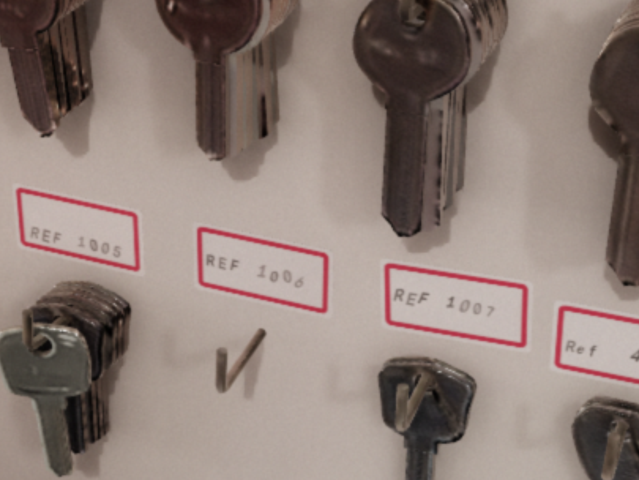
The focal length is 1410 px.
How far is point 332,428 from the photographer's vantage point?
360 mm

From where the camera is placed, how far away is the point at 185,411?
37.6cm

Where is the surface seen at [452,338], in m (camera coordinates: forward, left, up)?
(0.333, -0.031, -0.023)

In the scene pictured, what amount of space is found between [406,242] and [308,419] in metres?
0.062

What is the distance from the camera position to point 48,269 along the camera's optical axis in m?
0.371

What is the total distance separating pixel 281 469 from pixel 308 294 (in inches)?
2.20

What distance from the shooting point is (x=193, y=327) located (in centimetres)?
36.2

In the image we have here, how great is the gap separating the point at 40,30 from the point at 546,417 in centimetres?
14.6

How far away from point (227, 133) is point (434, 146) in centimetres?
4.7

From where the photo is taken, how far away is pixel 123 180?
1.142ft

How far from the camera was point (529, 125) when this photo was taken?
0.985ft

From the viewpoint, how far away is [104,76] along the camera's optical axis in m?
0.336

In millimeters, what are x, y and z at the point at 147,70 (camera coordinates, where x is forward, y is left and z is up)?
(331, 40, 40)

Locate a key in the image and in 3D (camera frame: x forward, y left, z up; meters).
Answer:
[63, 375], at (0.357, 0.063, -0.033)

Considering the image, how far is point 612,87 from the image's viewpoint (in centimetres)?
26.4
